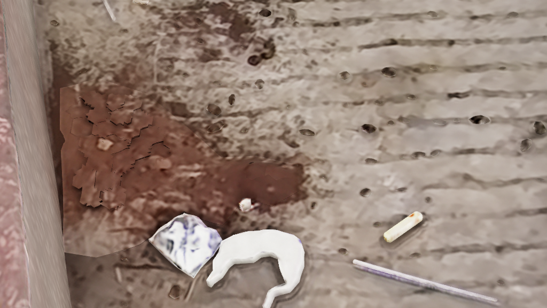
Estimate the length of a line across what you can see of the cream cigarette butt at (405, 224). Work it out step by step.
True span ≈ 3.3 cm
Opposite edges: (384, 239), (421, 214)
Span in the image = √((421 − 384)² + (239 − 214)²) = 45 px
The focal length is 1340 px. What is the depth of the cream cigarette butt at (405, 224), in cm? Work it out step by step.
Depth = focal length × true span / span in the image = 1340 × 3.3 / 45 = 98.3 cm
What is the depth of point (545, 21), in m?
1.063
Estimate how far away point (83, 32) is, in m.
1.062
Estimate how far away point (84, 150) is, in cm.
98.8
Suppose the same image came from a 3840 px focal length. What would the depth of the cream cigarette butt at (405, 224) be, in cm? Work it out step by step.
Depth = focal length × true span / span in the image = 3840 × 3.3 / 45 = 281.6 cm
